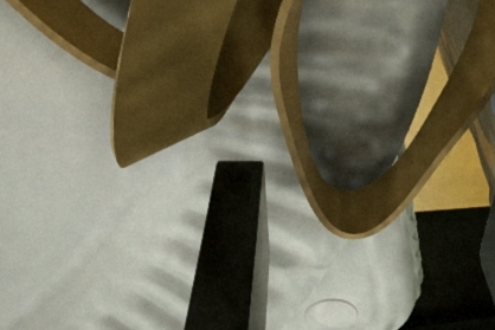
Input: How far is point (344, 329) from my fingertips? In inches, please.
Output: 2.3 inches
